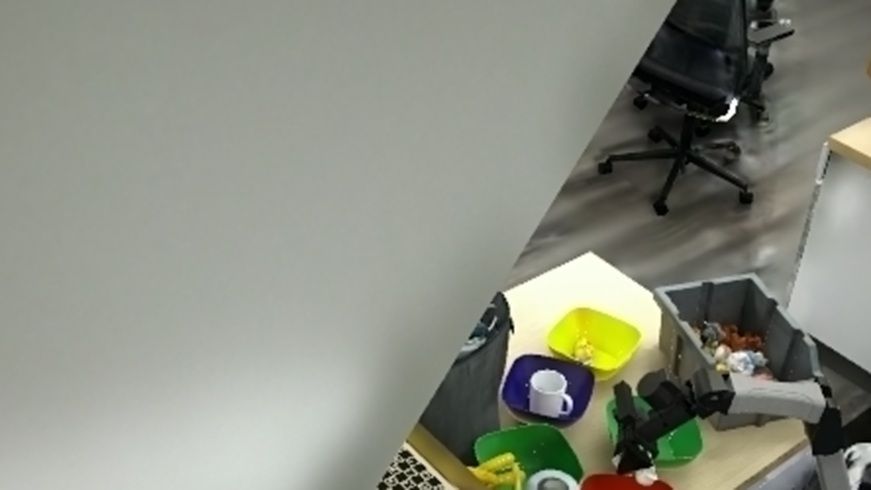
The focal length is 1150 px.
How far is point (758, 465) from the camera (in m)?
2.509
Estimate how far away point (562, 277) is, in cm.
303.8
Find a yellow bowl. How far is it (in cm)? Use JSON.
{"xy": [607, 363], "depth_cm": 275.4}
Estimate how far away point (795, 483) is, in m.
2.664
